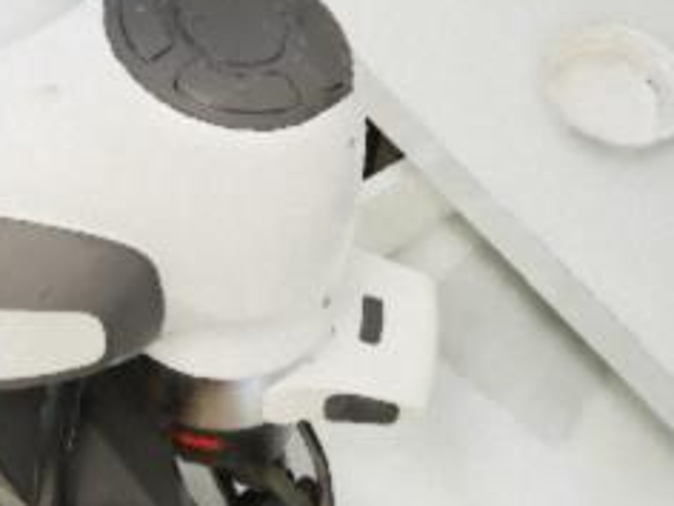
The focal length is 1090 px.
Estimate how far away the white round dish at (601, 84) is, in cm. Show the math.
Real size ≈ 8.4 cm
Edge pixels: (597, 22), (639, 148)
Apparent size = √((639 - 597)² + (148 - 22)²) = 133 px
Distance = focal length × real size / apparent size = 1090 × 8.4 / 133 = 68.8 cm
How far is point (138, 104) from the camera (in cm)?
28.5
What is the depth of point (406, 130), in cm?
64.9
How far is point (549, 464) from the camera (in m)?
0.713
